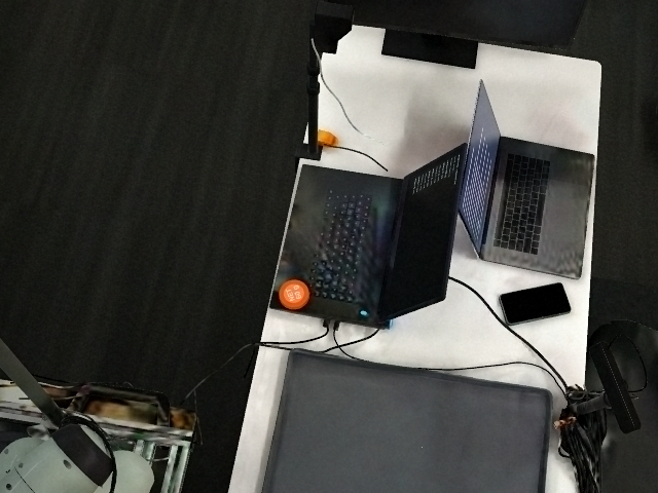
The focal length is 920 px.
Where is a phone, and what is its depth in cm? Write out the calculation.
Location: (539, 307)
Endpoints: (501, 310), (567, 297)
Size in the image = sqrt((567 - 501)^2 + (310 - 297)^2) = 67 px
Physical size: about 16.7 cm
Depth = focal length * physical size / size in the image = 920 * 16.7 / 67 = 229.3 cm
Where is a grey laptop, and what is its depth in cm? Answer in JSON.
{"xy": [536, 226], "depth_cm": 230.8}
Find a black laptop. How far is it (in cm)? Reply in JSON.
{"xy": [388, 238], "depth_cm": 225.0}
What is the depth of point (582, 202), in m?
2.344
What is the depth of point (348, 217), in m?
2.274
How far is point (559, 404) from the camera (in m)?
2.130
